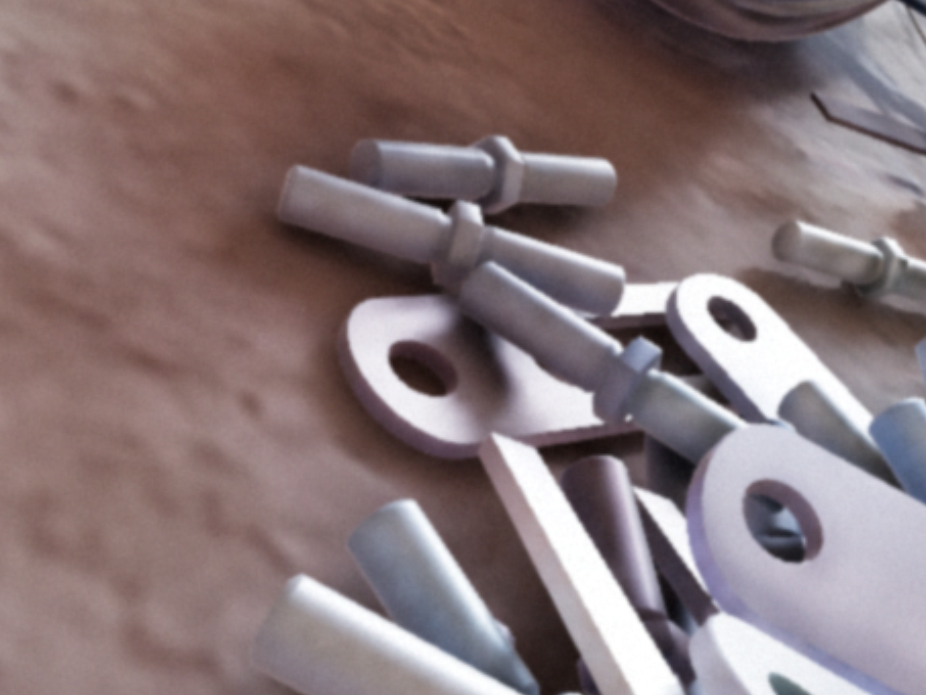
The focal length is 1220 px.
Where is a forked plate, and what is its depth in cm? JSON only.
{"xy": [859, 604], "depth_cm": 12.5}
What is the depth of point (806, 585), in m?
0.123
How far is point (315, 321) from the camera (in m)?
0.157
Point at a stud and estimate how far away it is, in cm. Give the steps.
Pixel: (465, 246)
Edges: (280, 194), (623, 292)
Size in pixels = √((623 - 280)² + (292 - 194)²) = 357 px
Real size ≈ 5.1 cm
Depth = focal length × real size / size in pixels = 1220 × 5.1 / 357 = 17.4 cm
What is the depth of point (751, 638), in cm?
10.3
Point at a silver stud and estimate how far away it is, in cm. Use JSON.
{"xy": [356, 646], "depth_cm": 9.1}
